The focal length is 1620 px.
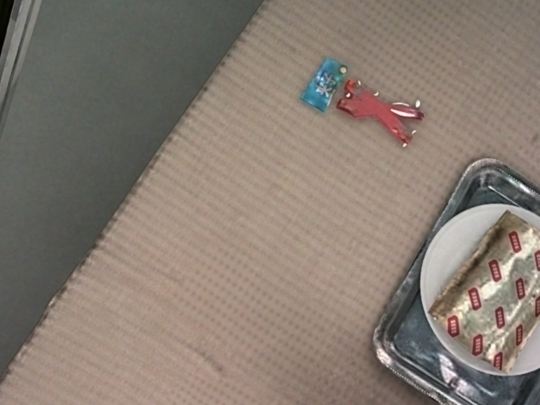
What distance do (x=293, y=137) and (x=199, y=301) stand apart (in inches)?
8.12

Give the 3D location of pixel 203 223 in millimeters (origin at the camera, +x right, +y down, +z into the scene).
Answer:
(-68, 21, 1682)

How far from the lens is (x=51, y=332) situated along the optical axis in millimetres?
1622

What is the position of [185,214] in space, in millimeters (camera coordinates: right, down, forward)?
(-87, 12, 1679)

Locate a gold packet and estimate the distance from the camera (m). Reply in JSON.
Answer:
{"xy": [513, 264], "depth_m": 1.709}

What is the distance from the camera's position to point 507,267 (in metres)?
1.71

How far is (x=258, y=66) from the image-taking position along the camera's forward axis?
5.681 feet

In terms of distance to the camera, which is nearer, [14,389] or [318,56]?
[14,389]

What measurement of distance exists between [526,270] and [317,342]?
23.5 cm

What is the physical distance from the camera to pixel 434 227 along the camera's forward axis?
1719 millimetres

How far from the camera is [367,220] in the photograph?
5.655 ft

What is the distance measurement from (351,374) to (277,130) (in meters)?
0.27

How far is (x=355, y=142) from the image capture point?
1.74 meters

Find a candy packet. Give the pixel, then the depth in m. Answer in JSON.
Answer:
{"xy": [336, 86], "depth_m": 1.741}

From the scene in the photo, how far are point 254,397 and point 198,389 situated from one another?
5.8 cm

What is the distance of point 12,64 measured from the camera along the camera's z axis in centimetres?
172.1

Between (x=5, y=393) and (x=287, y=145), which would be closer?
(x=5, y=393)

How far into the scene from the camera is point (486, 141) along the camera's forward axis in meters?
1.77
